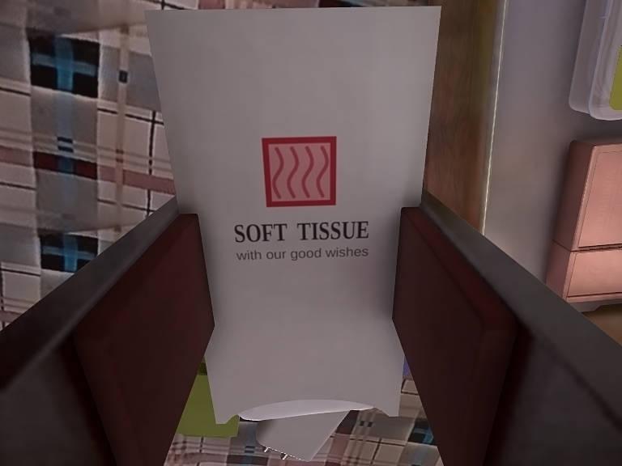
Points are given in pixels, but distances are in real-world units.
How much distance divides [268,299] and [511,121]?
0.447ft

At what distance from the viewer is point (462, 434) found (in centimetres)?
3.8

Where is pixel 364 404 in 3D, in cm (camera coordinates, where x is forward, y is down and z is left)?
(8.1, 3.9, -1.2)

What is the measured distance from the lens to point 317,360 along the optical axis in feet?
0.242

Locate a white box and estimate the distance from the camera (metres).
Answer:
(302, 281), 0.066 metres

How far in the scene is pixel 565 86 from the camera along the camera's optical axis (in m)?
0.146

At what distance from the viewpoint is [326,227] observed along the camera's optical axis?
6.2cm

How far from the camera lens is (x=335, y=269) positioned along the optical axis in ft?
0.215

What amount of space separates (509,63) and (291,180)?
129mm

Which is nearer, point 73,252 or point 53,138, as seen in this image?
point 53,138

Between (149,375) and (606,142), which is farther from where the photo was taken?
(606,142)

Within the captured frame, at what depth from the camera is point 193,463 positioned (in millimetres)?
227

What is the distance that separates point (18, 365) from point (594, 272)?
207 mm

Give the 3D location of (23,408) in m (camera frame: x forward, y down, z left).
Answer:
(0.027, 0.013, 0.022)

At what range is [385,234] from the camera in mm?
63

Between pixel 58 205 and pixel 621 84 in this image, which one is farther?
pixel 58 205

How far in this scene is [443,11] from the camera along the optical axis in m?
0.129
